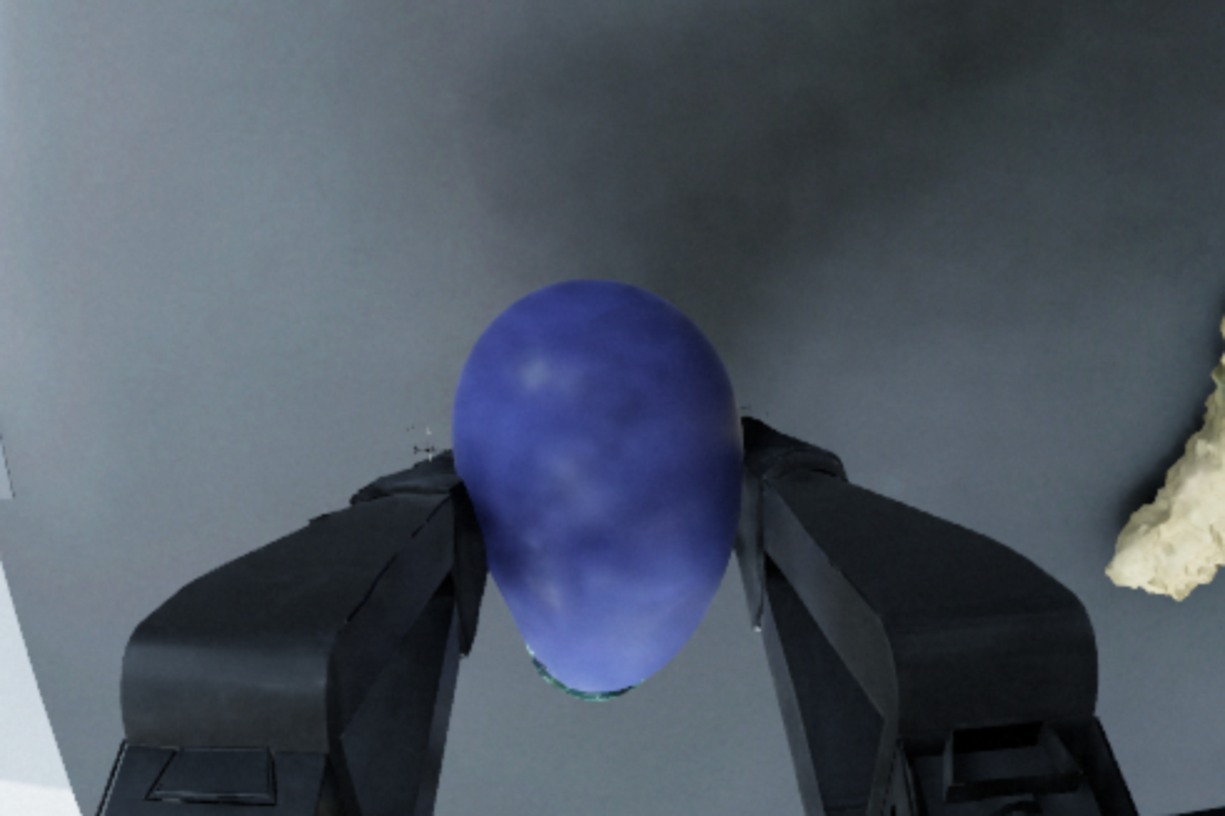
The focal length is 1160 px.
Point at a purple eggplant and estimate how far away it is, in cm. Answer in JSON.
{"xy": [632, 390], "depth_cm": 13.5}
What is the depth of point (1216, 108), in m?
0.194
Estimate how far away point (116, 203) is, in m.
0.199
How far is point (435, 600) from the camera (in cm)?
14.5
